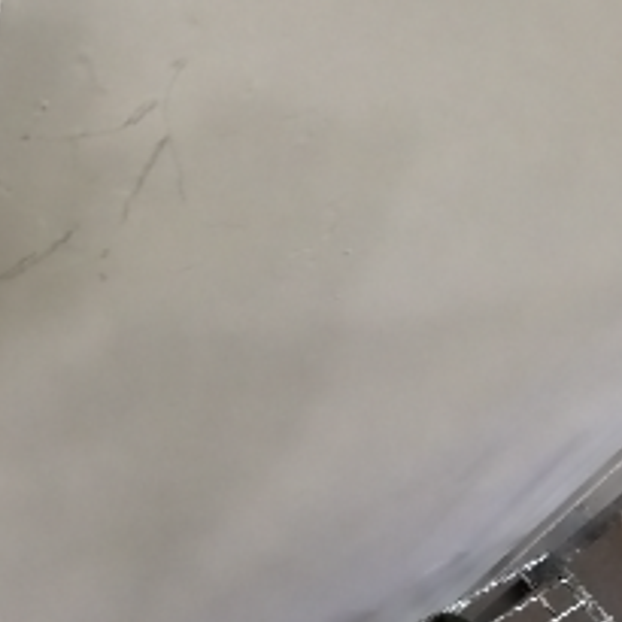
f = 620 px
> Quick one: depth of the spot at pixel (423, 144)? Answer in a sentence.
It's 242 millimeters away.
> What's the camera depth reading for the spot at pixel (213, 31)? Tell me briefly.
143 millimeters or so.
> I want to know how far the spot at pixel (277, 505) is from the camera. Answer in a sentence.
It's roughly 451 millimeters from the lens.
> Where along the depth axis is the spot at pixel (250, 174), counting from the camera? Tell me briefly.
Roughly 193 millimeters.
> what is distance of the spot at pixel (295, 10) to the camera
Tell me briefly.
155 millimeters or so.
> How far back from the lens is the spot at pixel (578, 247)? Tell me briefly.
Around 430 millimeters.
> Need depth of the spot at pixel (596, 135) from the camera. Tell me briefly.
Maybe 328 millimeters.
